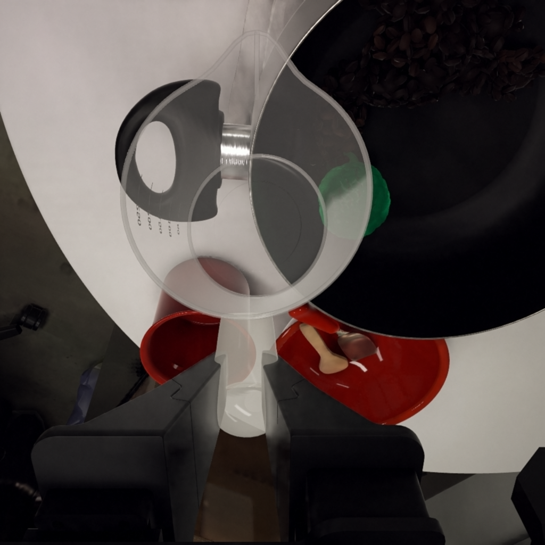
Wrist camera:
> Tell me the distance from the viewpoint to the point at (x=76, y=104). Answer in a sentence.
From the viewpoint of this photo, the point at (x=76, y=104) is 38.0 centimetres away.
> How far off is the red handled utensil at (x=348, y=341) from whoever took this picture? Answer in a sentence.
The image puts the red handled utensil at (x=348, y=341) at a depth of 50.3 centimetres.
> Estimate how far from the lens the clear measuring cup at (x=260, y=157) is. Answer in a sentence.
Along the camera's viewing axis, the clear measuring cup at (x=260, y=157) is 25.7 centimetres out.
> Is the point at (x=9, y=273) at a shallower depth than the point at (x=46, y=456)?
no
